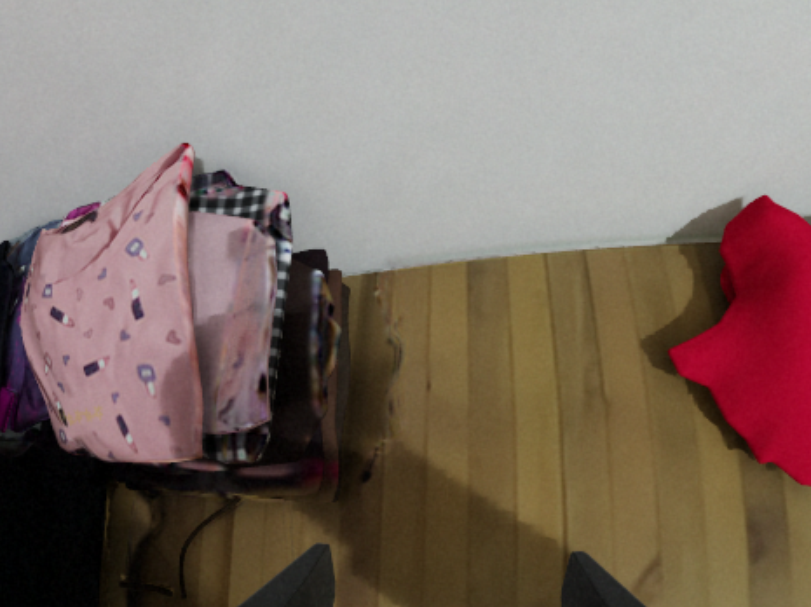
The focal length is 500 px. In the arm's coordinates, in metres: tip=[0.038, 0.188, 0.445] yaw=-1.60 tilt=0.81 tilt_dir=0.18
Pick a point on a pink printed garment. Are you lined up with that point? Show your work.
Pink printed garment: at (126, 281)
Going straight down, the gripper lands at: (529, 566)
Gap right in the image ~ -0.308 m
Gap up in the image ~ 0.195 m
Image right, in the arm's axes = (cos(yaw), sin(yaw)) = (cos(-1.60), sin(-1.60)) = (-0.029, -1.000)
Image up, in the arm's axes = (-sin(yaw), cos(yaw)) = (1.000, -0.029)
Move = gap right * image right + gap up * image up = -0.308 * (-0.029, -1.000) + 0.195 * (1.000, -0.029) = (0.204, 0.302) m
New position = tip + move = (0.038, 0.188) + (0.204, 0.302) = (0.242, 0.490) m
Distance to move = sqrt(0.204**2 + 0.302**2) = 0.364 m
Lined up (within 0.02 m)? 0.364 >= 0.02, so no
